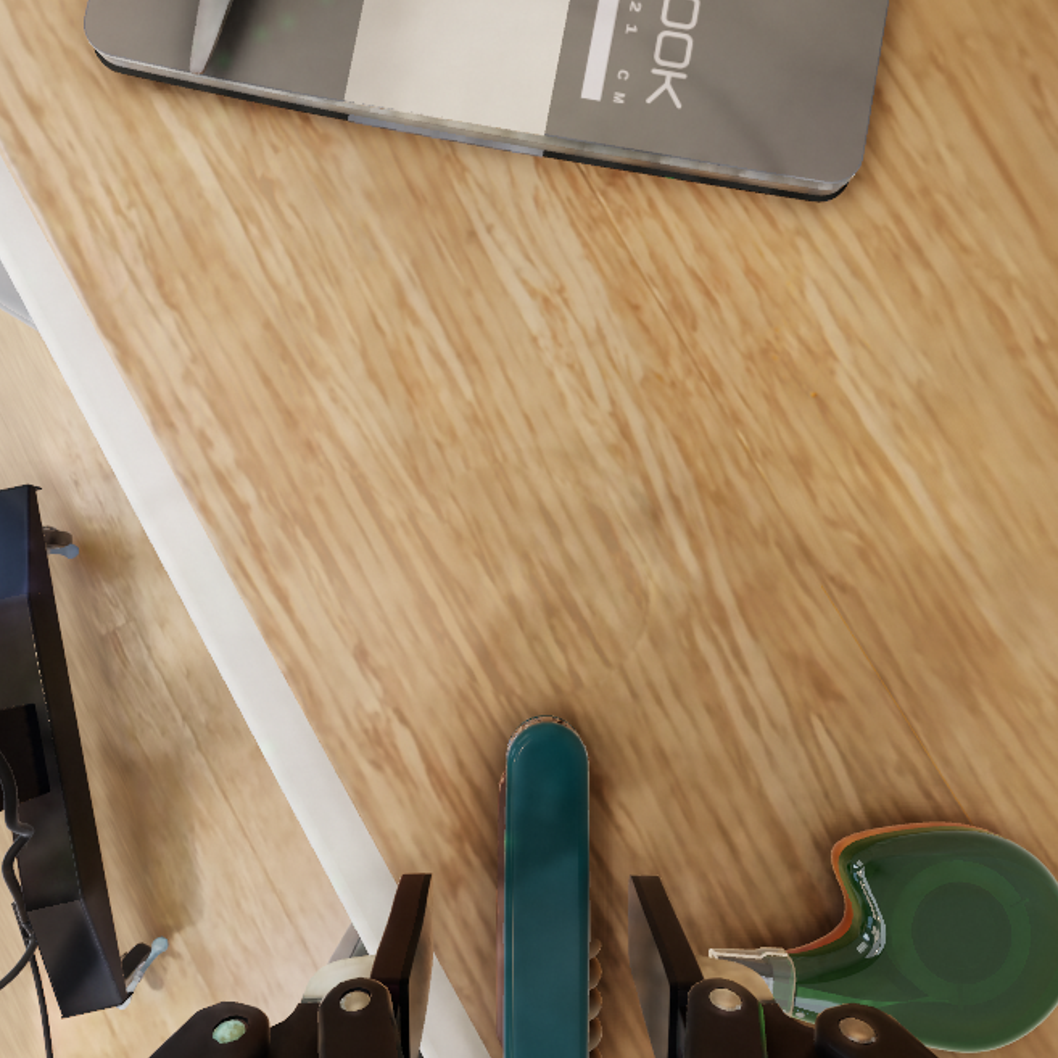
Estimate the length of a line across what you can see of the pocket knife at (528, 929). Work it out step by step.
Physical size ≈ 2.2 cm
Endpoints: (495, 929), (588, 929)
Apparent size = 588 - 495 = 93 px
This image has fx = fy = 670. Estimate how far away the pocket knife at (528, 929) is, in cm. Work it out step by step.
Distance from the camera = focal length · physical size / apparent size = 670 · 2.2 / 93 = 15.8 cm
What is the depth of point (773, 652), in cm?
17.5
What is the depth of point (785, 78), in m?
0.18
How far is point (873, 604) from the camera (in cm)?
17.6
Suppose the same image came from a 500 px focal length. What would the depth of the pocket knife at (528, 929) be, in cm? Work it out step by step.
Distance from the camera = focal length · physical size / apparent size = 500 · 2.2 / 93 = 11.8 cm
